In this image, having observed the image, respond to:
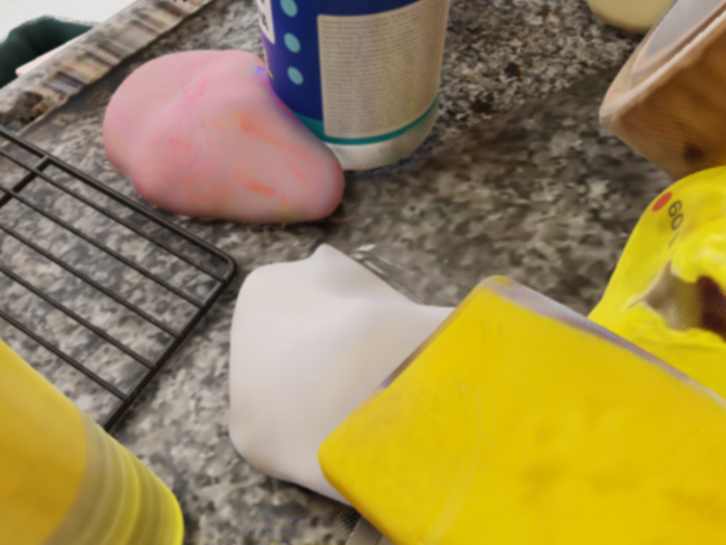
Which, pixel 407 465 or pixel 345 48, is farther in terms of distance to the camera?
pixel 345 48

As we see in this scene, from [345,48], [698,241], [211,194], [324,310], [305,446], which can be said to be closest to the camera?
[698,241]

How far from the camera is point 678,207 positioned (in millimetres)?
247

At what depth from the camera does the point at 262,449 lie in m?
0.234

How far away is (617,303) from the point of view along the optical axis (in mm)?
242

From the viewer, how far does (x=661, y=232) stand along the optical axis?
0.259 meters

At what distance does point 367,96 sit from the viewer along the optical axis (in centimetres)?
32.8

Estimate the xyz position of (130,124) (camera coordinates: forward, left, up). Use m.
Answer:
(0.376, 0.152, 0.097)

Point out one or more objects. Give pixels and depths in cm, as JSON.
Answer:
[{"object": "black wire rack", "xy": [125, 200], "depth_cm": 34.8}]

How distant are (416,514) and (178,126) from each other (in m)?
0.280

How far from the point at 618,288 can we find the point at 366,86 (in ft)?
0.541

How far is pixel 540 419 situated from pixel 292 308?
0.453 ft

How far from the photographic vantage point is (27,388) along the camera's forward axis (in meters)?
0.139

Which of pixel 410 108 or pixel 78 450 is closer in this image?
pixel 78 450

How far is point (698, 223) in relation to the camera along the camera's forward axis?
21.4 cm

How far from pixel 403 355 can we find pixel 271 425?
0.199 feet

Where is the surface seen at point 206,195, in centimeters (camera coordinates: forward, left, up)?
(34.5, 9.4, 4.6)

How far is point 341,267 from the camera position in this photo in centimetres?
29.2
